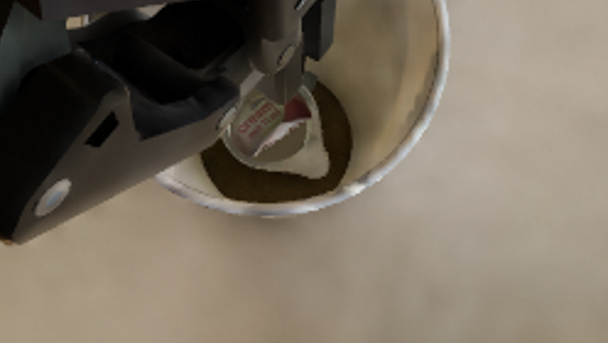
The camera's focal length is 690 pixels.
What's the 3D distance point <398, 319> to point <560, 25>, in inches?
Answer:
distance from point <398, 319> to point <560, 25> is roughly 5.6 inches
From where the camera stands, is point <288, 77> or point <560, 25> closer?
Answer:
Measured from the camera, the closer of point <288, 77> and point <560, 25> is point <288, 77>.
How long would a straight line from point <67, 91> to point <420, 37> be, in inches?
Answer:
From point <67, 91> to point <420, 37> it is 4.7 inches.
